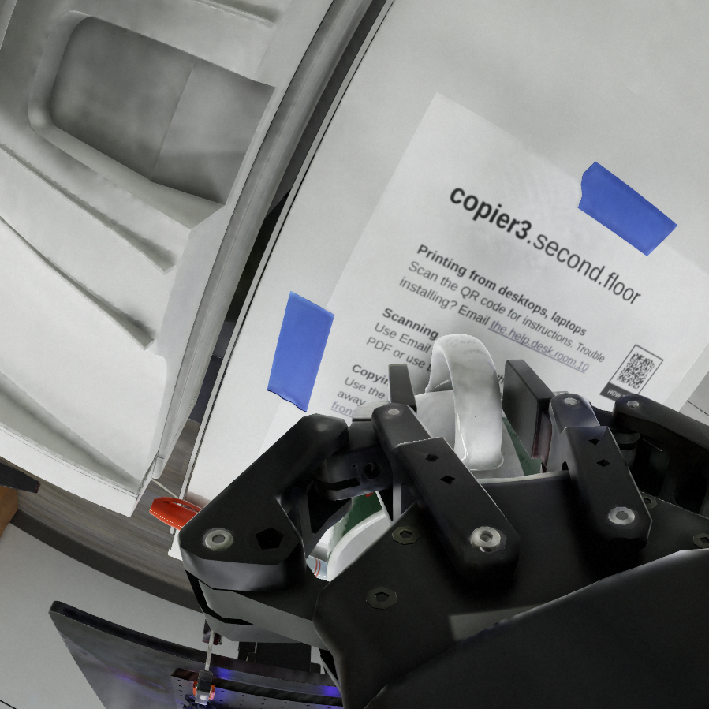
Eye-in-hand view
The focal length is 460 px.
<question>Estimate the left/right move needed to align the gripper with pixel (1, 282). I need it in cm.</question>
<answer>21.5 to the left</answer>
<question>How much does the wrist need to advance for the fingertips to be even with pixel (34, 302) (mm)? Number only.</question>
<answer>19</answer>
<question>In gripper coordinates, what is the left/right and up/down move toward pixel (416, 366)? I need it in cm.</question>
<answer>0.9 to the left; 1.8 down</answer>
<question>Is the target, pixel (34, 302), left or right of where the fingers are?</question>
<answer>left</answer>
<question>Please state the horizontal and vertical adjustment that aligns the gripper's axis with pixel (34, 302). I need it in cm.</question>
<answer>19.3 to the left; 2.9 up</answer>
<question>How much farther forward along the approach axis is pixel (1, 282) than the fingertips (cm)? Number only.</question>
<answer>1.9</answer>
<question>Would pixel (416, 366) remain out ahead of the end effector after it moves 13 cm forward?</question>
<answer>no</answer>
